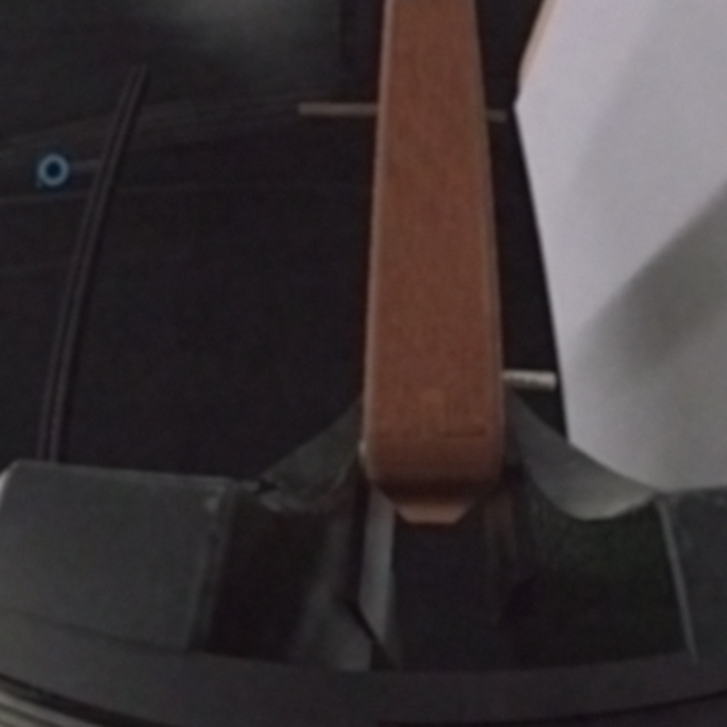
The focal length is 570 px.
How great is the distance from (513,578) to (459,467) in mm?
21

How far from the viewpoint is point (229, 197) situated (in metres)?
1.361

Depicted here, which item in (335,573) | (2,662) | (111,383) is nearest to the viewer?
(2,662)

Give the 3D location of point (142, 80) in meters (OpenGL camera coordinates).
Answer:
(-0.516, 0.625, -1.113)

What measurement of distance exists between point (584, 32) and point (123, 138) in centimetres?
104.7

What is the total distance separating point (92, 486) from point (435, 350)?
2.37 inches

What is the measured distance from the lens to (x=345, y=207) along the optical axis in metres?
1.370

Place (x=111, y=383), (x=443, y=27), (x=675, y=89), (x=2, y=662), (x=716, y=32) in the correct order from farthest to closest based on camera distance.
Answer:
1. (x=111, y=383)
2. (x=675, y=89)
3. (x=716, y=32)
4. (x=443, y=27)
5. (x=2, y=662)

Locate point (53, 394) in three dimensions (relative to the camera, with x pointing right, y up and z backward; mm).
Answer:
(-528, -63, -874)

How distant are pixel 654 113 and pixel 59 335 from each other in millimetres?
964

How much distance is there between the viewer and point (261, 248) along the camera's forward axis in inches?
50.21

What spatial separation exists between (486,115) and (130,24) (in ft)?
3.086

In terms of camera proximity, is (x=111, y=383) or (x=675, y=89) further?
(x=111, y=383)

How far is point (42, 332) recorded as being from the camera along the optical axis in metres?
1.186

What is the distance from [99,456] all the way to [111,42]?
3.375 ft

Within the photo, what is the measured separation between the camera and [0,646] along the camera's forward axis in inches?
1.22

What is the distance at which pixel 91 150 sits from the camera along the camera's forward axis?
4.432 ft

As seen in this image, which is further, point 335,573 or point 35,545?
point 335,573

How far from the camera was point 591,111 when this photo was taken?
273 millimetres

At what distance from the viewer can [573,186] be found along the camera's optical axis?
30.6 cm

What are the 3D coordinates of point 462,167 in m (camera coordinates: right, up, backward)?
(0.018, 0.036, -0.098)

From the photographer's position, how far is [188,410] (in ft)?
3.863

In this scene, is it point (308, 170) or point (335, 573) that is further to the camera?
point (308, 170)
